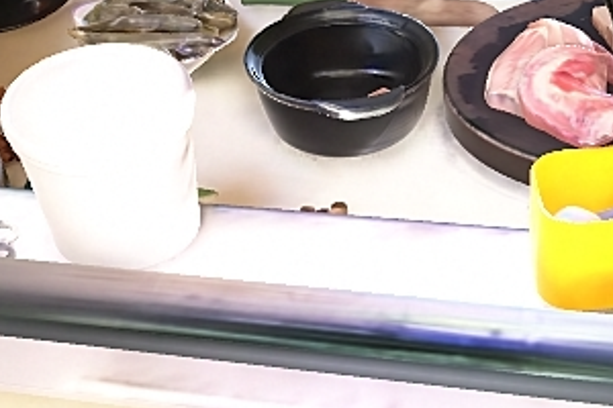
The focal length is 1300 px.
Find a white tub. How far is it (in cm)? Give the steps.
Location: (115, 154)
Endpoints: (20, 159), (193, 153)
Span in pixels = sqrt((193 - 20)**2 + (159 - 153)**2) = 173 px
Physical span ~ 11.3 cm
Distance = focal length * physical span / span in pixels = 1300 * 11.3 / 173 = 84.9 cm
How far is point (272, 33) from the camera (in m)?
1.27
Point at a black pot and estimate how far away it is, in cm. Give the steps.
Location: (293, 70)
Endpoints: (243, 55), (426, 101)
Span in pixels = sqrt((426 - 243)**2 + (101 - 55)**2) = 189 px
Physical span ~ 17.9 cm
Distance = focal length * physical span / span in pixels = 1300 * 17.9 / 189 = 123.1 cm
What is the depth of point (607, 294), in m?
0.79
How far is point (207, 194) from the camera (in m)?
1.20
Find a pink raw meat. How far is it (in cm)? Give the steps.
Location: (573, 78)
Endpoints: (527, 121), (606, 80)
Span in pixels = sqrt((606 - 527)**2 + (121 - 80)**2) = 89 px
Physical span ~ 8.4 cm
Distance = focal length * physical span / span in pixels = 1300 * 8.4 / 89 = 122.7 cm
